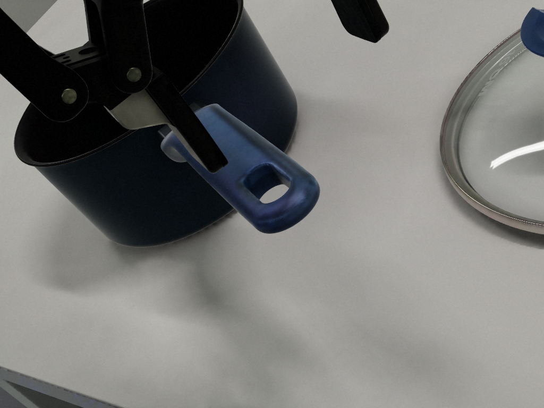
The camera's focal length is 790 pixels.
**Estimate depth: the surface at (57, 65).
a: 216 mm
b: 105 mm**
a

**How far from the camera would you say the surface at (86, 48) is?
a: 127 mm
b: 234 mm**
b

**Measure the surface at (57, 65) to the surface at (86, 48), straight line.**
20 mm.

**What's the camera's distance to the surface at (107, 388)?
a: 428 mm
b: 1250 mm
c: 732 mm**
a

**Depth estimate for the surface at (120, 175), please.
a: 448 mm
b: 262 mm**
a

**Relative to the camera, is the surface at (349, 140) nearer than the surface at (372, 30)?
a: No
b: Yes**
a

